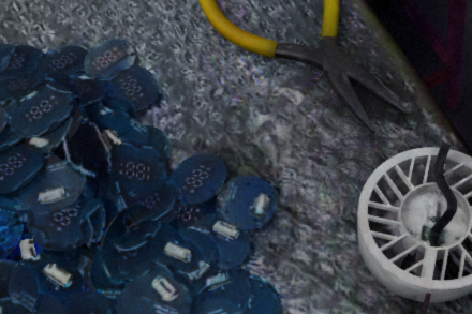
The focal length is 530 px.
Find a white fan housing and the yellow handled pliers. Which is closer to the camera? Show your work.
White fan housing: pixel (402, 198), depth ≈ 26.1 cm
Yellow handled pliers: pixel (341, 62), depth ≈ 31.7 cm
Depths: 26.1 < 31.7
Closer to the camera: white fan housing
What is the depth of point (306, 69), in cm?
32.7
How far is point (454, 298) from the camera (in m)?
0.26
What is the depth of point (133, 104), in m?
0.32
